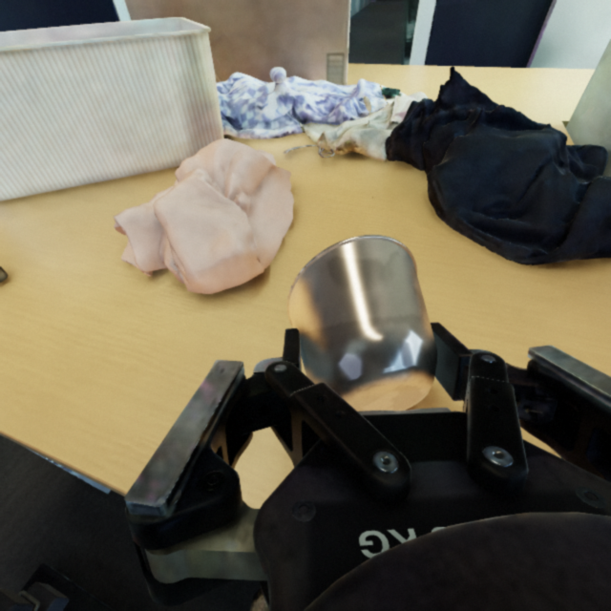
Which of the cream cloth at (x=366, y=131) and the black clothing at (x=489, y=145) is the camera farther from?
I think the cream cloth.
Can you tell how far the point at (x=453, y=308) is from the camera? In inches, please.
Roughly 11.0 inches from the viewpoint.
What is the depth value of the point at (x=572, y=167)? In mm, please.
It's 398 millimetres away.
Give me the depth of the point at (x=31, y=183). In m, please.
0.452 metres.
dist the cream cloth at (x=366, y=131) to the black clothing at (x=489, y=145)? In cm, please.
Best guess: 19.6 centimetres.
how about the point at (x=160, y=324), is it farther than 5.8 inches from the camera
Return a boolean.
true
